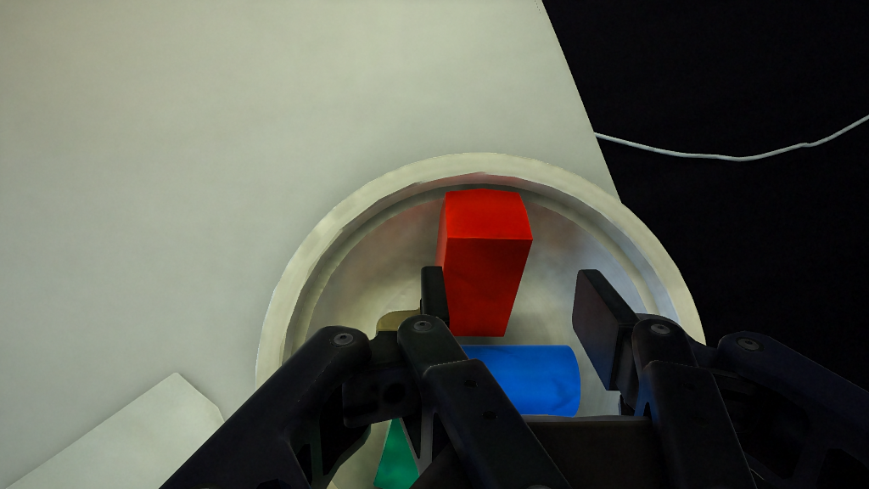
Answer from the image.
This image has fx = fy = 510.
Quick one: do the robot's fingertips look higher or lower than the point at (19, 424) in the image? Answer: higher
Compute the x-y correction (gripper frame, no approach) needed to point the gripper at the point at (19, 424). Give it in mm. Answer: left by 198, down by 72
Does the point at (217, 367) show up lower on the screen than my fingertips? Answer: yes
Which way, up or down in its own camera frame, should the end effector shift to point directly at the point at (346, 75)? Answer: up
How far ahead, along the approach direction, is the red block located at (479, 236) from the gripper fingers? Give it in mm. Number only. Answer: 7
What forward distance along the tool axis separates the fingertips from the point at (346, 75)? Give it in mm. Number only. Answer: 111
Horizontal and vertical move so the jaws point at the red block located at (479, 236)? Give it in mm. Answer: left by 9, up by 16
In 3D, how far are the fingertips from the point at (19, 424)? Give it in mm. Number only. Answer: 212
